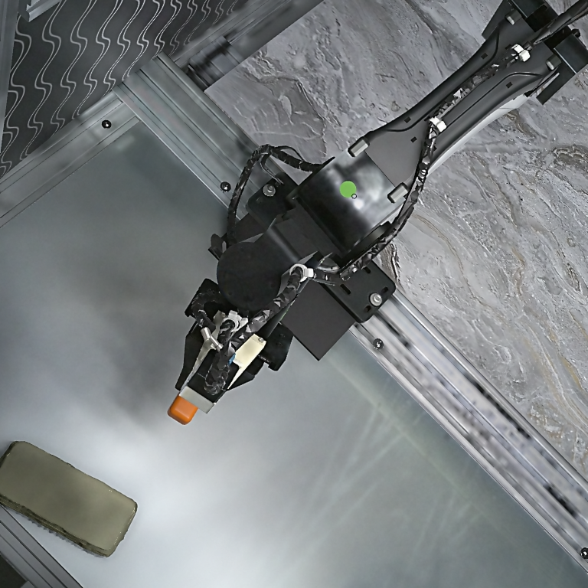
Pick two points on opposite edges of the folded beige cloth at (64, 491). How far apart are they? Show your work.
True size ≈ 6.2 cm
Opposite edges: (46, 527), (77, 469)
Apparent size = √((77 − 46)² + (527 − 469)²) = 66 px
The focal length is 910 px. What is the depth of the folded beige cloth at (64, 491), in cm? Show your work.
Depth = focal length × true size ÷ apparent size = 910 × 6.2 ÷ 66 = 85.5 cm
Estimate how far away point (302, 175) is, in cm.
112.7
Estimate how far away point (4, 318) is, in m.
0.945
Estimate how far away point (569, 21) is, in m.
0.766
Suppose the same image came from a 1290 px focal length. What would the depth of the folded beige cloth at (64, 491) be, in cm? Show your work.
Depth = focal length × true size ÷ apparent size = 1290 × 6.2 ÷ 66 = 121.2 cm
